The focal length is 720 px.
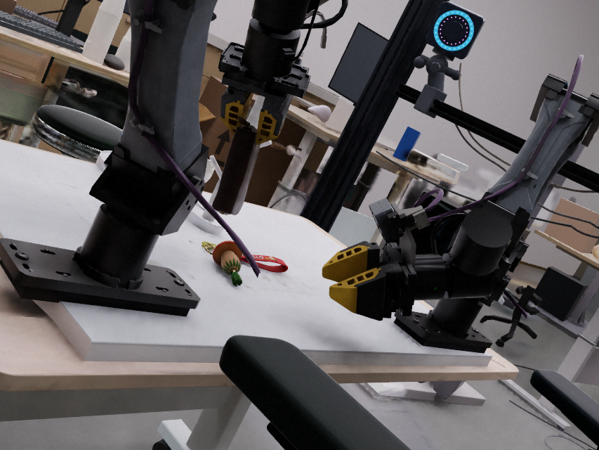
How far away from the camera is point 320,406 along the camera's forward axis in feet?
1.772

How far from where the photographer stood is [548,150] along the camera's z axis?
0.947m

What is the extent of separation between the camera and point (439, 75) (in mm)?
2097

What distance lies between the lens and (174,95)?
0.577m

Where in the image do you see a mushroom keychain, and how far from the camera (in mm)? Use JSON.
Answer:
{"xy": [228, 260], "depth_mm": 916}

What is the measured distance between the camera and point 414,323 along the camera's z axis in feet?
3.481

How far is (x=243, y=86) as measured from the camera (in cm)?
78.5

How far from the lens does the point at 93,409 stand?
1.245 metres

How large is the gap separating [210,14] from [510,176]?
531mm

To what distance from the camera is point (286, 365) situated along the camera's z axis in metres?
0.584

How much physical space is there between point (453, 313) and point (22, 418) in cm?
70.6

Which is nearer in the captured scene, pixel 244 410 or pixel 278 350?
pixel 278 350

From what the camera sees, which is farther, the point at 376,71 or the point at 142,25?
the point at 376,71

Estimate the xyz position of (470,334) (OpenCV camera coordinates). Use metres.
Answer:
(0.274, 0.175, 1.160)

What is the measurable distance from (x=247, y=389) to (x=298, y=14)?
395 millimetres

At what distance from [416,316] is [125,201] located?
57.3cm

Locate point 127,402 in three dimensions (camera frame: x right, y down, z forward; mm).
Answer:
(-312, 322, 1295)

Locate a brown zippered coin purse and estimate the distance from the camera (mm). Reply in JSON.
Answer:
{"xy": [246, 147], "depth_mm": 824}
